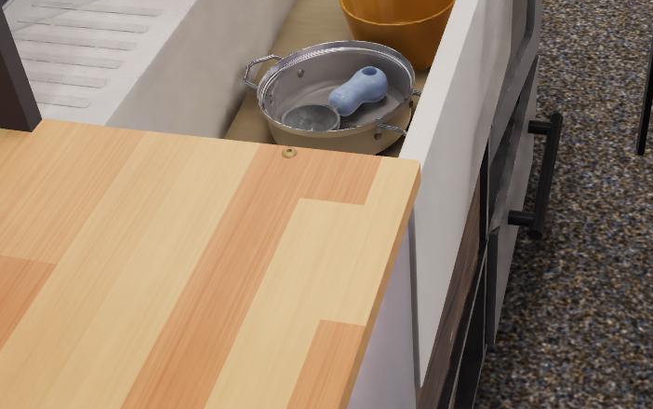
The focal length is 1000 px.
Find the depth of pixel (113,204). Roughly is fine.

46 cm.

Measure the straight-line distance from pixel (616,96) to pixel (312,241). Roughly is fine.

105 cm.

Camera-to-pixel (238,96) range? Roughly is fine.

68 cm.

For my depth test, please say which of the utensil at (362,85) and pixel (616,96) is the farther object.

Pixel (616,96).

